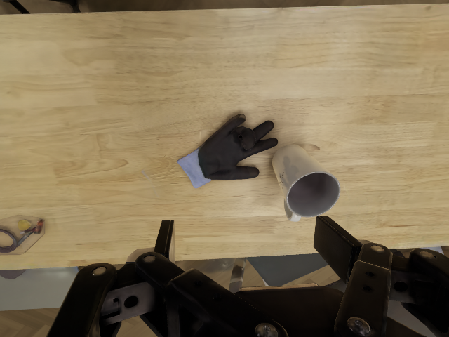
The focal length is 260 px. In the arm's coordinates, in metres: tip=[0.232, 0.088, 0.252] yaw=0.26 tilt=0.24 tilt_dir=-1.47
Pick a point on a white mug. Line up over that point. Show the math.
White mug: at (310, 193)
Spot straight below the gripper: (217, 104)
Gap right in the image: about 0.164 m
Gap up in the image: about -0.137 m
Image right, in the arm's axes = (cos(yaw), sin(yaw)) = (cos(0.26), sin(0.26)) = (0.966, 0.257)
Image up, in the arm's axes = (-sin(yaw), cos(yaw)) = (-0.257, 0.966)
Move = gap right * image right + gap up * image up = 0.164 * (0.966, 0.257) + (-0.137) * (-0.257, 0.966) = (0.194, -0.090) m
Target = tip + move = (0.232, 0.088) + (0.194, -0.090) = (0.426, -0.002) m
Length of the move = sqrt(0.194^2 + (-0.090)^2) = 0.214 m
Lined up before the move (within 0.02 m)? 0.214 >= 0.02, so no
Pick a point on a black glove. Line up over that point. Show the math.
Black glove: at (215, 152)
Spot straight below the gripper: (217, 104)
Gap right in the image: about -0.003 m
Gap up in the image: about -0.087 m
Image right, in the arm's axes = (cos(yaw), sin(yaw)) = (cos(0.26), sin(0.26)) = (0.966, 0.257)
Image up, in the arm's axes = (-sin(yaw), cos(yaw)) = (-0.257, 0.966)
Move = gap right * image right + gap up * image up = -0.003 * (0.966, 0.257) + (-0.087) * (-0.257, 0.966) = (0.019, -0.085) m
Target = tip + move = (0.232, 0.088) + (0.019, -0.085) = (0.251, 0.003) m
Length of the move = sqrt(0.019^2 + (-0.085)^2) = 0.087 m
Lined up before the move (within 0.02 m)? 0.087 >= 0.02, so no
